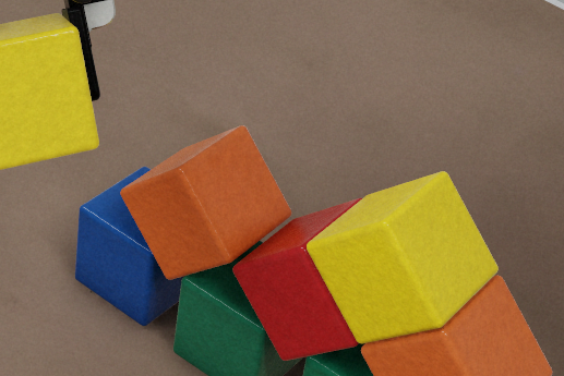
Query: Range to the yellow block at 2,87, in millimeters?
Result: 532 mm
Query: How broad is the orange block at 200,199, in millimeters?
Result: 66 mm
Query: distance from the red block at 271,277 to the orange block at 200,199, in millimeters?
Result: 47 mm
Query: What's the distance from my viewpoint to the red block at 271,277, in millimeters?
Result: 611 mm
